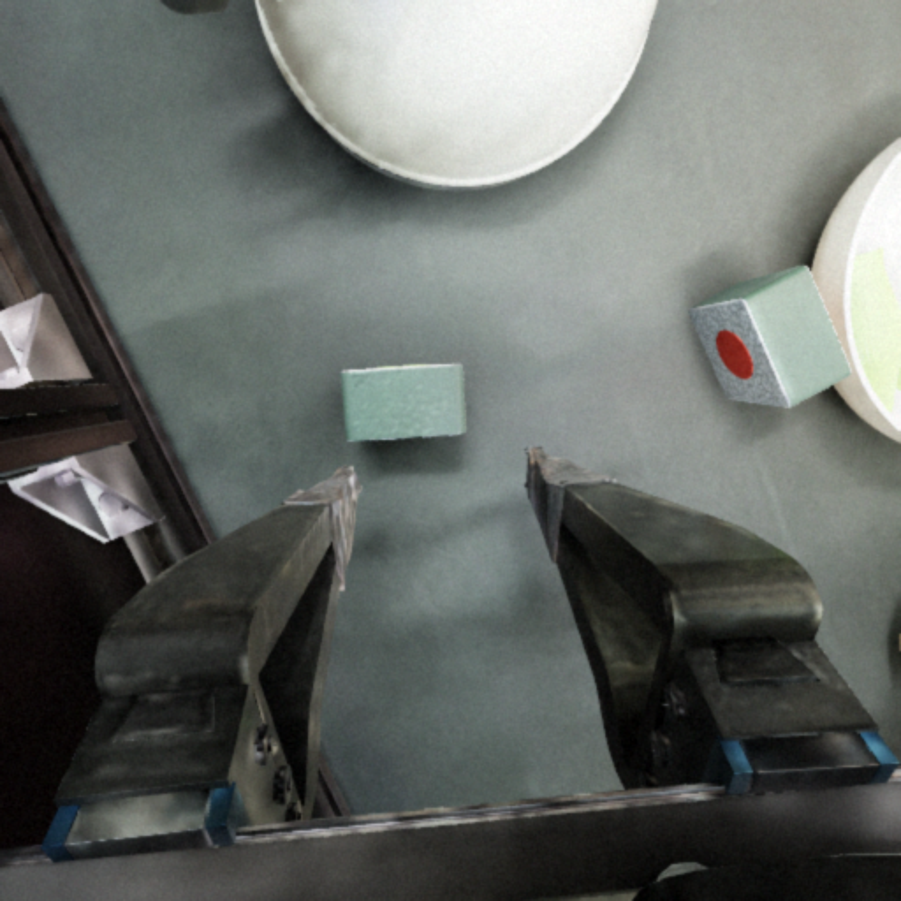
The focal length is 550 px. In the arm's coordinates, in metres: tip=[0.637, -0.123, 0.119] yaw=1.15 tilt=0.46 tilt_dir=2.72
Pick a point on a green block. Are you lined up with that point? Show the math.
Green block: at (419, 395)
Where the gripper would land: (437, 439)
Offset right in the image ≈ -0.005 m
Offset up in the image ≈ 0.019 m
Image right, in the arm's axes = (cos(yaw), sin(yaw)) = (cos(1.15), sin(1.15)) = (0.408, 0.913)
Image up, in the arm's axes = (-sin(yaw), cos(yaw)) = (-0.913, 0.408)
Move = offset right × image right + offset up × image up = -0.005 × (0.408, 0.913) + 0.019 × (-0.913, 0.408) = (-0.019, 0.003) m
Goal = tip + move = (0.637, -0.123) + (-0.019, 0.003) = (0.618, -0.120) m
Length of the move = √((-0.019)² + 0.003²) = 0.019 m
Lined up (within 0.02 m)? 0.019 < 0.02, so yes
